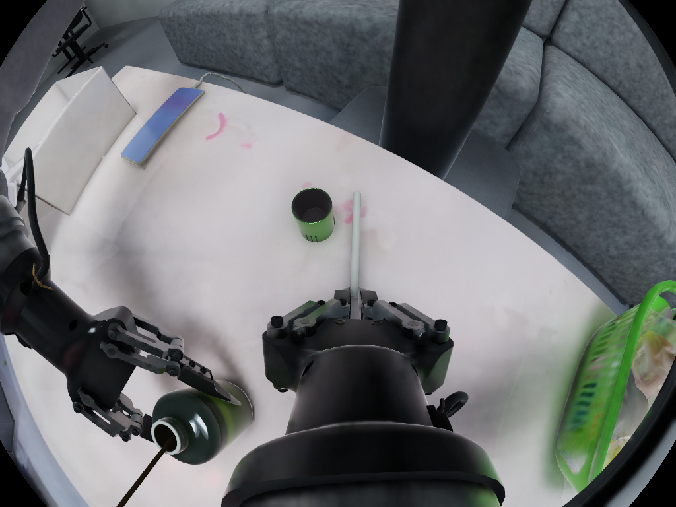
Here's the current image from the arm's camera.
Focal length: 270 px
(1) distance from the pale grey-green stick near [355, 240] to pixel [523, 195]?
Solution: 74.8 cm.
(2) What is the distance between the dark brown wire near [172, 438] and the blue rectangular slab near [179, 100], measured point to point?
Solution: 46.7 cm.
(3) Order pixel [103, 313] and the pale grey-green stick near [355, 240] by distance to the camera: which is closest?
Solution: Pixel [103, 313].
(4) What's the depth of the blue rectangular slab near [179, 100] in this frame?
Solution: 34.1 cm.
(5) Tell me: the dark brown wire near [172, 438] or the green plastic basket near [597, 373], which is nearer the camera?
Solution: The dark brown wire.
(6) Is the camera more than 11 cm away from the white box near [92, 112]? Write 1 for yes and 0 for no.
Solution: 1
